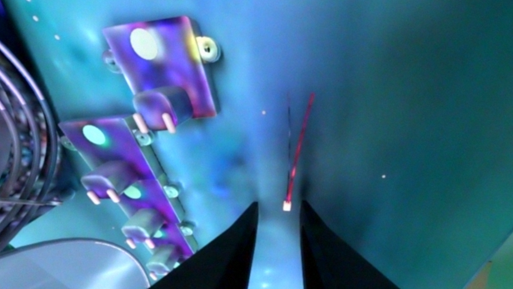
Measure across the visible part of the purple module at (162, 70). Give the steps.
Real size ≈ 4.1 cm
Opposite edges: (155, 19), (172, 133)
Apparent size = sqrt((172 - 155)^2 + (133 - 19)^2) = 115 px
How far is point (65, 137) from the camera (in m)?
0.094
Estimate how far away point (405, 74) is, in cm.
8.0
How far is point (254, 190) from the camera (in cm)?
11.7
